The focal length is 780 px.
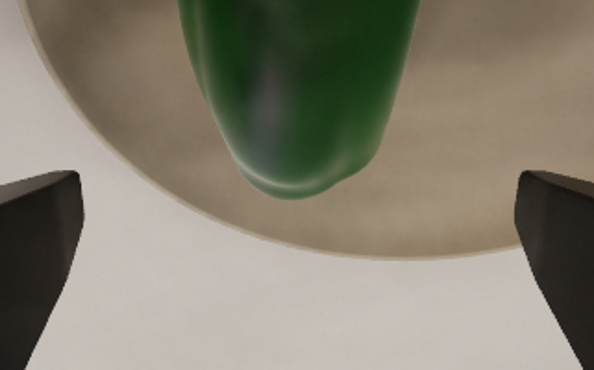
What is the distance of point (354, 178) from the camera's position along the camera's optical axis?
27.8 centimetres

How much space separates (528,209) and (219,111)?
0.245 feet

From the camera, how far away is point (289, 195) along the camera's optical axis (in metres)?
0.21

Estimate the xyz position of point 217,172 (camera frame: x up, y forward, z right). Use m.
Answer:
(0.004, 0.263, -0.027)

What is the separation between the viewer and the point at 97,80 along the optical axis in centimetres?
22.9

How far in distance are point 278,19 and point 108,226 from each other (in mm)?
180

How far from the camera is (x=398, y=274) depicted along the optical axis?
0.34 meters

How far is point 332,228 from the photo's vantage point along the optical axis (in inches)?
10.88

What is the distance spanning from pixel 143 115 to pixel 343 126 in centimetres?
9.2

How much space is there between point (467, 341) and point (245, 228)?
158 mm

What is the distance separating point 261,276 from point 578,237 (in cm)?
22.9

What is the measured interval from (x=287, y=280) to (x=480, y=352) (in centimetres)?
10.8

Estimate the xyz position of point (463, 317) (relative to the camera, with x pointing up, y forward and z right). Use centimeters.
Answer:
(-5.9, 36.0, 7.5)

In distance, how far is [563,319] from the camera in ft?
0.40

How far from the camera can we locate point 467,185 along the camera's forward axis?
0.915ft

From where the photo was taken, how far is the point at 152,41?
0.24 metres

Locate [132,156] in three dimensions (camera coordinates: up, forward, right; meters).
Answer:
(0.009, 0.241, -0.051)

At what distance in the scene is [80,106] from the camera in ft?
0.73
